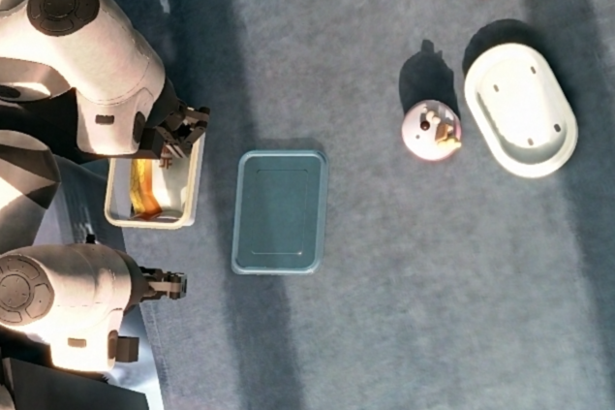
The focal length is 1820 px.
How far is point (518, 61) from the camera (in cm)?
209.4
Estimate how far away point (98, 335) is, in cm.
187.1
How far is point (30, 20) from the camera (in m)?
1.798
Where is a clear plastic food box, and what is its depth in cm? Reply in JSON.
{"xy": [121, 202], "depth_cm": 217.1}
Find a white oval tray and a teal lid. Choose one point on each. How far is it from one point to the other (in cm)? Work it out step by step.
White oval tray: at (528, 121), depth ≈ 207.5 cm
Teal lid: at (281, 244), depth ≈ 212.6 cm
Gap across the image ≈ 31.7 cm
Depth gap = 212.6 - 207.5 = 5.1 cm
Distance = √(gap across the image² + depth gap²) = √(31.7² + 5.1²) = 32.1 cm
